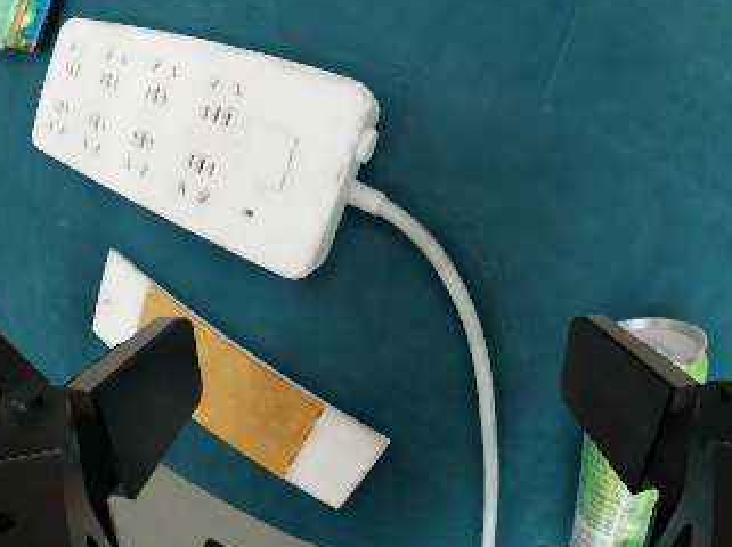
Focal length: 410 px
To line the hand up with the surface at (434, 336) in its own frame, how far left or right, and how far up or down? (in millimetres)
Right: 28 mm; down: 39 mm
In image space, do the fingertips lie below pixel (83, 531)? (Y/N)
N
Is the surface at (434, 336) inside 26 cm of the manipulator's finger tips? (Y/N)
Y
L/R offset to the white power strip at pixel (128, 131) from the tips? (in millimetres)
Left: 132 mm
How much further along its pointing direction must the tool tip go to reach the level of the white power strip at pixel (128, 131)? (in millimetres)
108 mm
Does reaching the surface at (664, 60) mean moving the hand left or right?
Right
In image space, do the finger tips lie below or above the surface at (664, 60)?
Below
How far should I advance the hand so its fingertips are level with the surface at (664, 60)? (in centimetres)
8.0 cm
